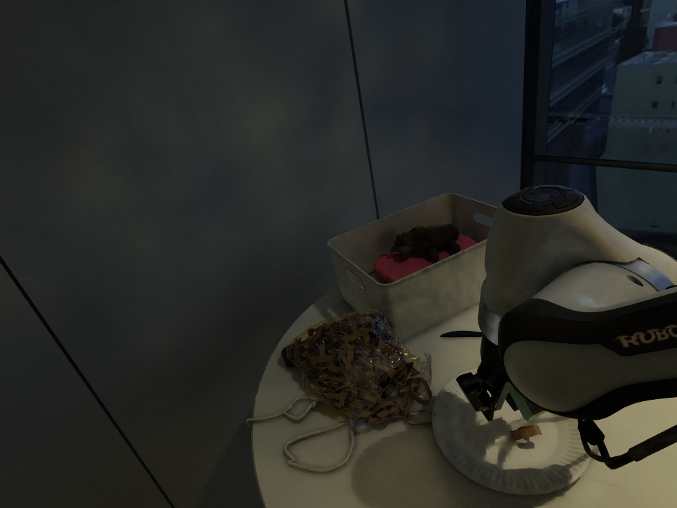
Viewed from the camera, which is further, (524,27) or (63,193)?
(524,27)

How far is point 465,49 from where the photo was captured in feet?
4.895

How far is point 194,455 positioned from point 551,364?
3.928 ft

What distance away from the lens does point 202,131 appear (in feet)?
3.144

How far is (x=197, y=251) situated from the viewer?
40.50 inches

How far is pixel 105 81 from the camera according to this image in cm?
81.1

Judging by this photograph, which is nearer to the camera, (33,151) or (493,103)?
(33,151)

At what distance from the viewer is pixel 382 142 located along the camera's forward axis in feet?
4.414

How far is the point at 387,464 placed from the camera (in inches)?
23.64

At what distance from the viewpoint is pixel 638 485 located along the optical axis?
0.510 metres

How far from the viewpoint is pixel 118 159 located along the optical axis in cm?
86.2

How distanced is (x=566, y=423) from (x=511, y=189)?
1.601 metres

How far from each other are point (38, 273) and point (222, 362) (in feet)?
1.713

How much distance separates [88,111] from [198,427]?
88.7 cm

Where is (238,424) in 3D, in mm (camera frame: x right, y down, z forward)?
(-319, 548, 1268)

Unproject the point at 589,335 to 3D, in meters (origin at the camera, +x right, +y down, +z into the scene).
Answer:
(0.168, 0.055, 0.266)

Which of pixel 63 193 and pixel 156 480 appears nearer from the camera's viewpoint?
pixel 63 193
